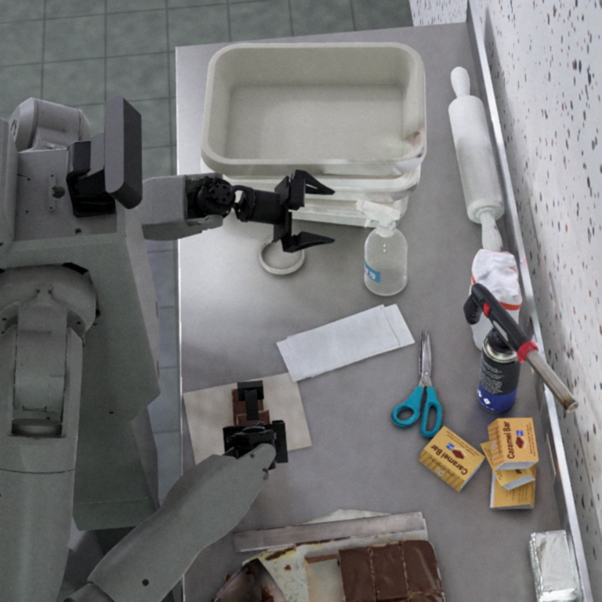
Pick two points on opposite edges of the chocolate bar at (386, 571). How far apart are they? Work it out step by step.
Actual size ≈ 5.1 cm
Edges: (373, 573), (404, 570)
Apparent size = √((404 - 373)² + (573 - 570)²) = 31 px
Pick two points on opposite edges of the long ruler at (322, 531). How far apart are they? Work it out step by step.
Actual size ≈ 32.1 cm
Edges: (233, 542), (423, 519)
Apparent size = √((423 - 233)² + (542 - 519)²) = 191 px
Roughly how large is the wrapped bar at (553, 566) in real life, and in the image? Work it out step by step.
Actual size ≈ 10.6 cm
Edges: (547, 531), (559, 596)
Apparent size = √((559 - 547)² + (596 - 531)²) = 66 px
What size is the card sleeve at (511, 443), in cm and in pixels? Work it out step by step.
Actual size ≈ 7.5 cm
Edges: (490, 446), (535, 440)
Apparent size = √((535 - 490)² + (446 - 440)²) = 45 px
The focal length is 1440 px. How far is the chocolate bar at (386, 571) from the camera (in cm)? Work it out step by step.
Depth = focal length · actual size / apparent size = 1440 · 5.1 / 31 = 236.9 cm
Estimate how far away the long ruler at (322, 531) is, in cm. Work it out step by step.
Depth = focal length · actual size / apparent size = 1440 · 32.1 / 191 = 242.0 cm
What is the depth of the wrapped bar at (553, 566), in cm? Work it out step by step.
Depth = focal length · actual size / apparent size = 1440 · 10.6 / 66 = 231.3 cm
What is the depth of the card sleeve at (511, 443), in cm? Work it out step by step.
Depth = focal length · actual size / apparent size = 1440 · 7.5 / 45 = 240.0 cm
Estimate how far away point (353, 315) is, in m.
2.671
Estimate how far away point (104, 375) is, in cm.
228.1
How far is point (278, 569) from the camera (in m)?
2.383
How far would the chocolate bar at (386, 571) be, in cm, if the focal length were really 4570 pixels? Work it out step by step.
Depth = focal length · actual size / apparent size = 4570 · 5.1 / 31 = 751.8 cm
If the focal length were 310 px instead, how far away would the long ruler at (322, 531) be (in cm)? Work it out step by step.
Depth = focal length · actual size / apparent size = 310 · 32.1 / 191 = 52.1 cm
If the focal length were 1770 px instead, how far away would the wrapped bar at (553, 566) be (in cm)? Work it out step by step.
Depth = focal length · actual size / apparent size = 1770 · 10.6 / 66 = 284.3 cm
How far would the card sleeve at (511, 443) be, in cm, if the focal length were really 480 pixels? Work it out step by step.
Depth = focal length · actual size / apparent size = 480 · 7.5 / 45 = 80.0 cm
